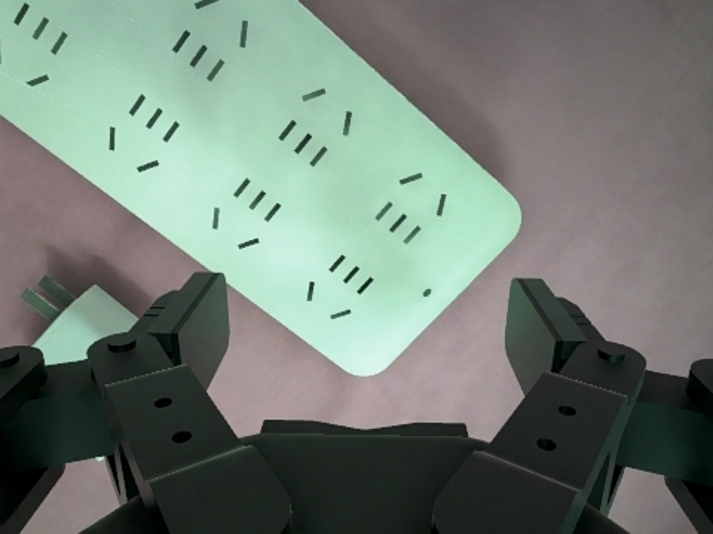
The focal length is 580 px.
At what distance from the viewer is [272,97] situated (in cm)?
18.7

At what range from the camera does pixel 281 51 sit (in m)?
0.182

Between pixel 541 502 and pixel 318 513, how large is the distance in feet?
0.086

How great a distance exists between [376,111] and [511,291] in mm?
77

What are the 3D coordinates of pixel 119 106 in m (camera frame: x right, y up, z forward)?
(-0.077, 0.052, 0.189)

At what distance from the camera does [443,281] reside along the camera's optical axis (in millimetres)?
208

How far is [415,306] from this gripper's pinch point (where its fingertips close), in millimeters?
61

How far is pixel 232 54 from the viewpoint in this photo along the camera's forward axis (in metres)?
0.183

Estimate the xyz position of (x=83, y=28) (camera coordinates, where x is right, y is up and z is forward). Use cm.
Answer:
(-8.4, 7.4, 18.2)

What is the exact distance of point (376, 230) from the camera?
202 mm

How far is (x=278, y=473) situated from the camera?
77 mm

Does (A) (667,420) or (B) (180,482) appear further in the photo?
(A) (667,420)

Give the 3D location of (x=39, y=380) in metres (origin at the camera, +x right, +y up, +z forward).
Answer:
(-0.055, -0.020, 0.102)

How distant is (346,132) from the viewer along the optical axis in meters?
0.191

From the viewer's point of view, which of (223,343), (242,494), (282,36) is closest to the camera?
(242,494)

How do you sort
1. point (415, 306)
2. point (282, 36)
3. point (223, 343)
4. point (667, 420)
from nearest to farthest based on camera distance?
point (667, 420) → point (223, 343) → point (282, 36) → point (415, 306)

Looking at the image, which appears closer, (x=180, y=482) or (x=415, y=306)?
(x=180, y=482)

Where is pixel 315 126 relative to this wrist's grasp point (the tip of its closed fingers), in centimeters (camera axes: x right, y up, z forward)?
(-1.6, 5.6, 3.6)

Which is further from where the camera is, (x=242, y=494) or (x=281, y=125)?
(x=281, y=125)

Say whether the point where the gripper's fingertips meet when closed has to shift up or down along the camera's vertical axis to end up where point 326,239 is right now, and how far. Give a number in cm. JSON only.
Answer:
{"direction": "up", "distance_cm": 2.0}

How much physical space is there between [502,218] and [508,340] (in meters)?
0.062

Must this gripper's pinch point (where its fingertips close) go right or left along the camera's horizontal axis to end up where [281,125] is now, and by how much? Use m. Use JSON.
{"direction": "left", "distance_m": 0.027}

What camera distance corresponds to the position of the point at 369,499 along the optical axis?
72 millimetres

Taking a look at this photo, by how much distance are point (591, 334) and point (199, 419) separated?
85mm

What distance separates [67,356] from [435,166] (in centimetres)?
15.5

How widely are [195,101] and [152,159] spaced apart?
25mm

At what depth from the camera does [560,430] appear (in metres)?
0.076
